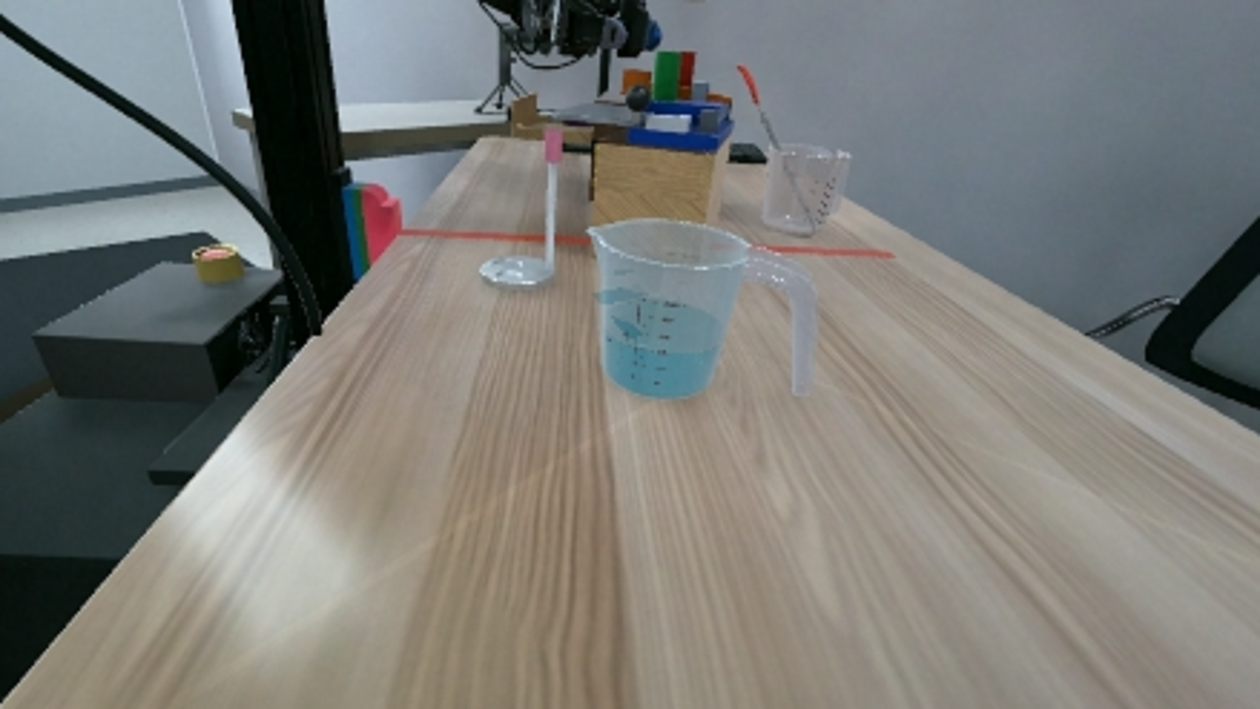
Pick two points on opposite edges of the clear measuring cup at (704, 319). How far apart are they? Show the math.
Physical size ~ 10.7 cm
Endpoints: (702, 221), (706, 387)
Size in pixels = sqrt((706 - 702)**2 + (387 - 221)**2) = 166 px
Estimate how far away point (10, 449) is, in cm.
61.0
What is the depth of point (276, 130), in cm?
54.3
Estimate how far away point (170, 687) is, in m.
0.19
